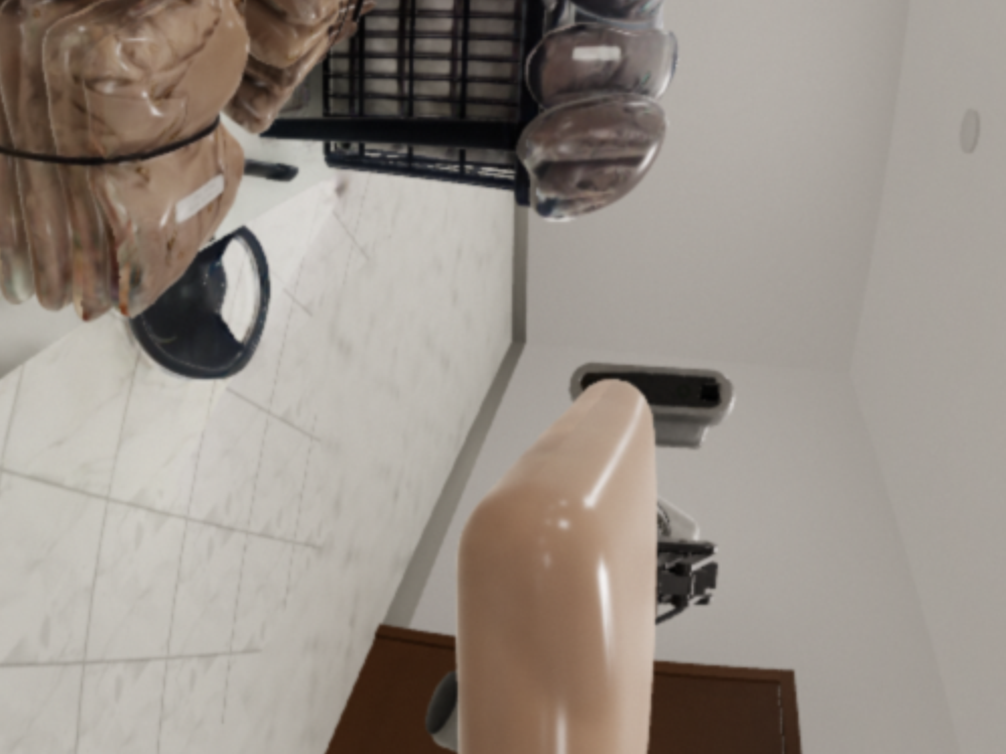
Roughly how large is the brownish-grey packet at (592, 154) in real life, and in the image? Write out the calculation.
Physical size ≈ 12.9 cm
Endpoints: (528, 171), (665, 136)
Size in pixels = sqrt((665 - 528)^2 + (171 - 136)^2) = 141 px
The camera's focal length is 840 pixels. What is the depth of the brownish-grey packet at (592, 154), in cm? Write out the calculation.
Depth = focal length * physical size / size in pixels = 840 * 12.9 / 141 = 76.9 cm
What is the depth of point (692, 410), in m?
0.47
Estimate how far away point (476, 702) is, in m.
0.14
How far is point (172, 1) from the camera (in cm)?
36.9
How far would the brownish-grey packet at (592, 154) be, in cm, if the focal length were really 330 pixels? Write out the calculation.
Depth = focal length * physical size / size in pixels = 330 * 12.9 / 141 = 30.2 cm
